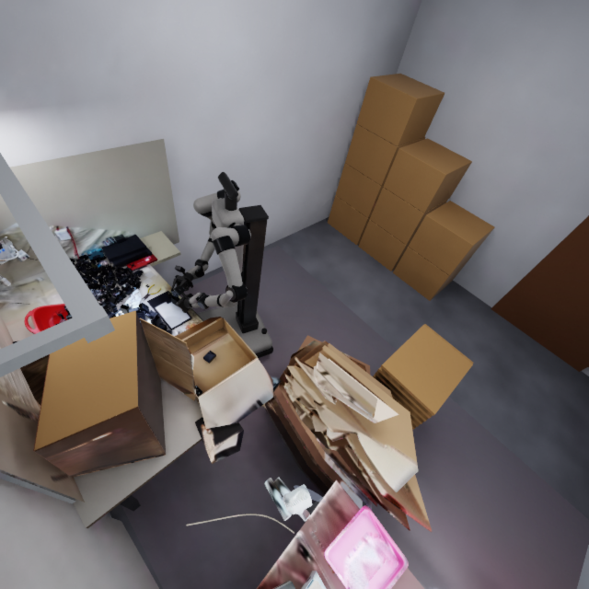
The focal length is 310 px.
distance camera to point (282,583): 1.13 metres
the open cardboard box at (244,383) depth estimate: 1.52 metres
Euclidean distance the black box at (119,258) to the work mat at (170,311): 0.51 metres
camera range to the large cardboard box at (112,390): 0.93 metres
